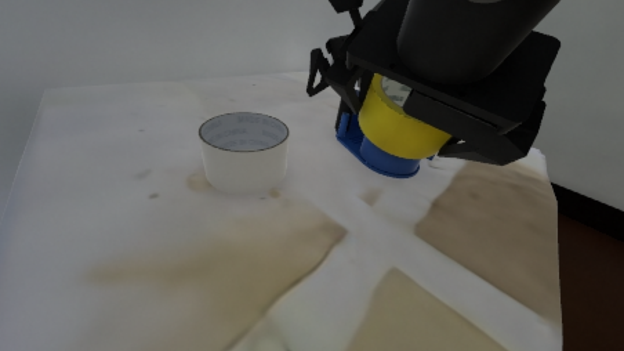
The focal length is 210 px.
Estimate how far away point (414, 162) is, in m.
0.231
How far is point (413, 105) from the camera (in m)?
0.131
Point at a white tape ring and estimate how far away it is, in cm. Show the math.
Position in the image: (234, 173)
Edge pixels: (201, 153), (286, 153)
Size in pixels = 286 - 201 = 85 px
Physical size: about 7.2 cm
Depth = focal length * physical size / size in pixels = 210 * 7.2 / 85 = 17.8 cm
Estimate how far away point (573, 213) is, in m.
0.981
